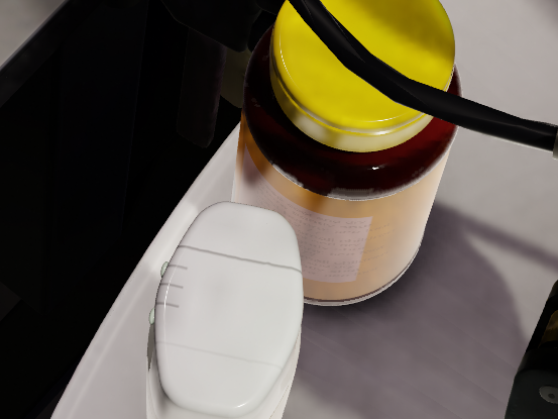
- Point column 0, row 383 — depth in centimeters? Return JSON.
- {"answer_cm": 157}
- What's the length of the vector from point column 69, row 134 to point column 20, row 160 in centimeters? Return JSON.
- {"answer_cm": 5}
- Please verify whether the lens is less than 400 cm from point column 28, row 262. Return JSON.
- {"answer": true}
